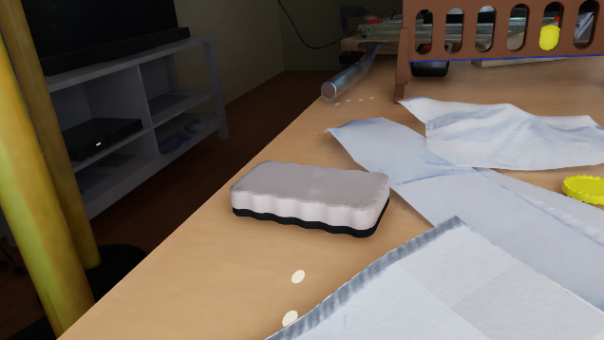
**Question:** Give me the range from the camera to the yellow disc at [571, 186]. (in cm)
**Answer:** 28.9 cm

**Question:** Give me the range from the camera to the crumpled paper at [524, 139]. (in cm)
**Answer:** 35.9 cm

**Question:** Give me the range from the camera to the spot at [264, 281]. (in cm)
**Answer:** 22.9 cm

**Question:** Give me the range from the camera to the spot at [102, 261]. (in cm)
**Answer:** 141.7 cm

